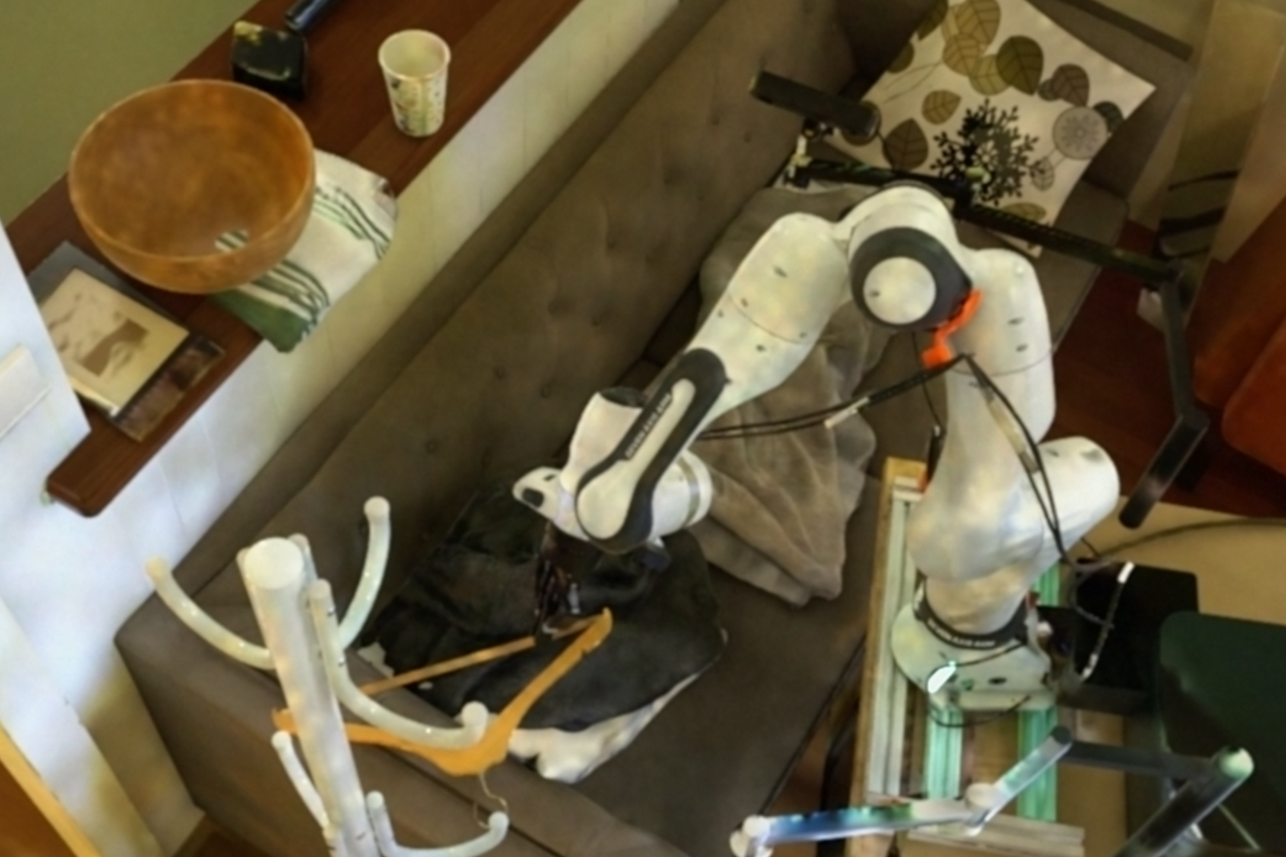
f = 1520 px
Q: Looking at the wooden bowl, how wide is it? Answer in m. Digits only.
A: 0.28
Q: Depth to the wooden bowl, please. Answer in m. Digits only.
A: 1.86
